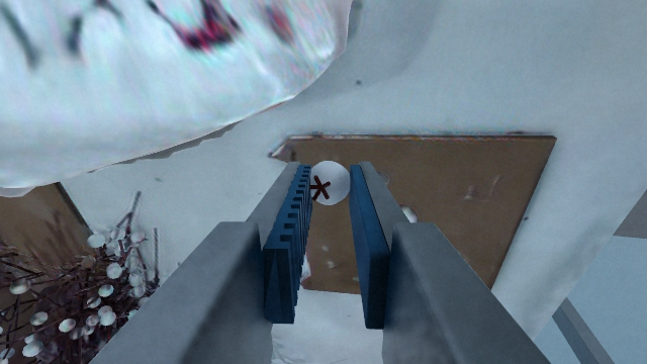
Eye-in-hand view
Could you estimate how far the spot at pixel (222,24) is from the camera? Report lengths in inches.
Roughly 3.4 in from the viewpoint.
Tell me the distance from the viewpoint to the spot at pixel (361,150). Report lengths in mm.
Roughly 155 mm.
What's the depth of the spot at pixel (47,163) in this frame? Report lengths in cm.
Approximately 6.2 cm.
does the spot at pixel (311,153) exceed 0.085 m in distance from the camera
Yes.
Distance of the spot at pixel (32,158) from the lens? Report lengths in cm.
Maybe 6.0 cm.
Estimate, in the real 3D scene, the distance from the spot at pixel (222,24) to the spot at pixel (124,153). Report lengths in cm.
Close to 5.2 cm.
